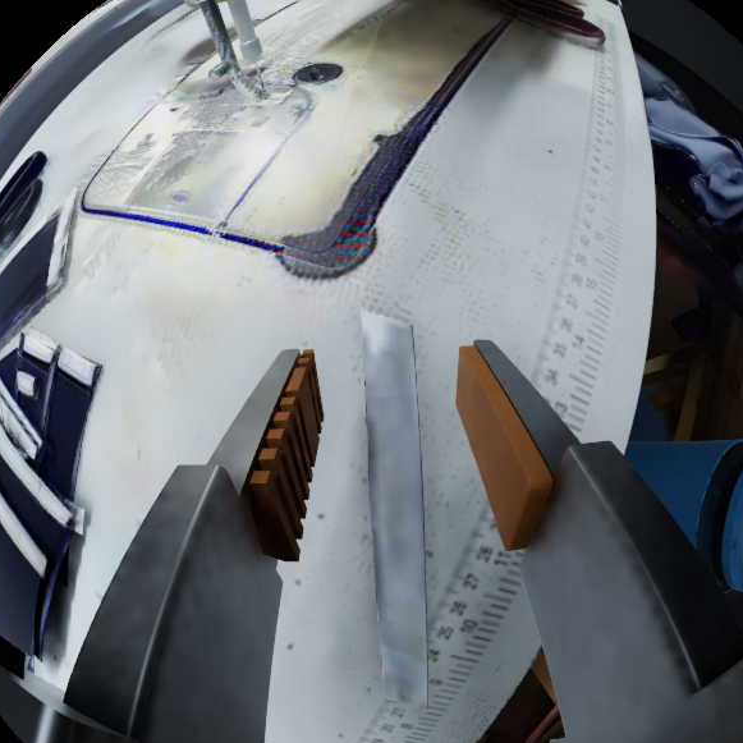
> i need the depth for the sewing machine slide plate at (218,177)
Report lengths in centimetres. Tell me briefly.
About 10.8 cm from the camera.
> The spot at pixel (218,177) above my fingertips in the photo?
Yes.
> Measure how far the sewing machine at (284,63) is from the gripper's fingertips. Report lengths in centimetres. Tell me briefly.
roughly 20.8 cm
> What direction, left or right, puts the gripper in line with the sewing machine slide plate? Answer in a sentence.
I'm going with left.
